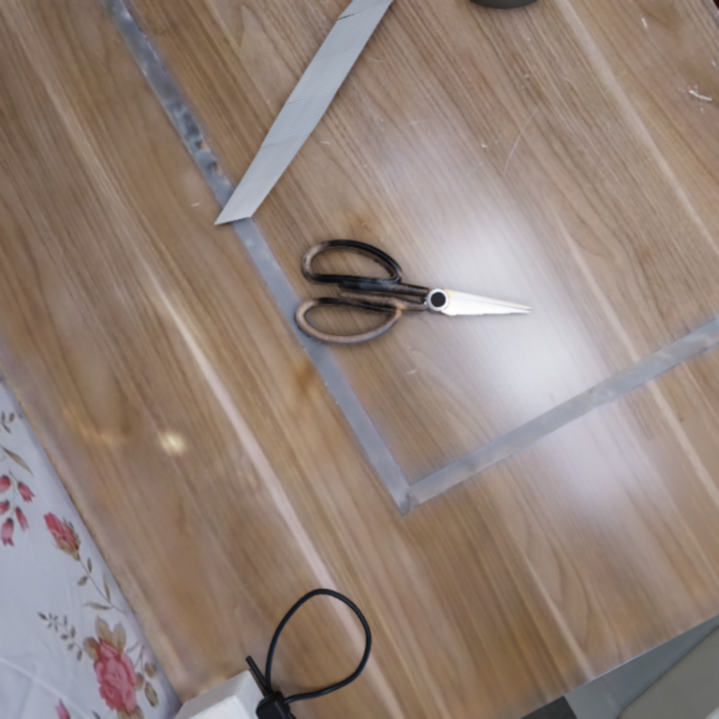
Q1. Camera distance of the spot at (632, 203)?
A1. 519 mm

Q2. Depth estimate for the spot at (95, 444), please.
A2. 542 mm

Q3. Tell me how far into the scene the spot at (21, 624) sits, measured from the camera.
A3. 416 mm

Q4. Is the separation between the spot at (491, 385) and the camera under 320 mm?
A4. no

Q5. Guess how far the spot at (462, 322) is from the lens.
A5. 526 mm

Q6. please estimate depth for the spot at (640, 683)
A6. 1346 mm

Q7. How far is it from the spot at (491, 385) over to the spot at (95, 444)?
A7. 371 mm

